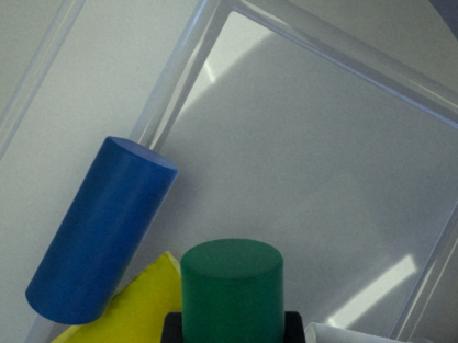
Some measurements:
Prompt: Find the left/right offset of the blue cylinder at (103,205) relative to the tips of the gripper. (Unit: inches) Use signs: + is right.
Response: -1.7

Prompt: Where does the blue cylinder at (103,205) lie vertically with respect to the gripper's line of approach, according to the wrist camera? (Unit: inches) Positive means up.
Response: 1.4

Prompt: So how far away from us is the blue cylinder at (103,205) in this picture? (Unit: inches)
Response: 4.3

